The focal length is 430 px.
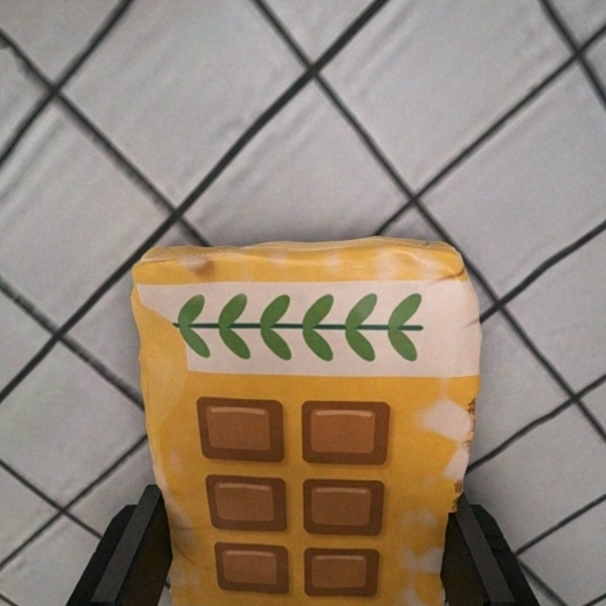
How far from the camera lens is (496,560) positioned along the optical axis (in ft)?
0.334

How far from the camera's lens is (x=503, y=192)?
0.353 feet

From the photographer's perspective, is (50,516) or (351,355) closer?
(351,355)

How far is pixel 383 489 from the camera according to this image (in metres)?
0.109

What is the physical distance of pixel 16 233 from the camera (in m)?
0.111

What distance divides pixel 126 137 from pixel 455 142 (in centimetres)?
7.9

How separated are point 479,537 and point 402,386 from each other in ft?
0.139

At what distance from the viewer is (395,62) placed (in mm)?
98

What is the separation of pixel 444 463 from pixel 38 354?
114 millimetres

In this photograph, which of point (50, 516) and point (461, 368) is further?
point (50, 516)

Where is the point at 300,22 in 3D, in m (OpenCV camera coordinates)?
(0.000, -0.061, 0.094)

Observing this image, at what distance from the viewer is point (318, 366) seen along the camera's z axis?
10.0cm

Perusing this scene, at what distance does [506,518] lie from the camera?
0.454 feet

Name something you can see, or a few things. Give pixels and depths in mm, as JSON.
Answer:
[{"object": "yellow curry box", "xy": [283, 523], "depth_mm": 114}]

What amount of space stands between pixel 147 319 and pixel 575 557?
15.9 cm

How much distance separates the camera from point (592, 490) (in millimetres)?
135

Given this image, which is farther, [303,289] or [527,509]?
[527,509]

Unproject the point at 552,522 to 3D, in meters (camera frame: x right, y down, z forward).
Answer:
(0.082, 0.072, 0.139)
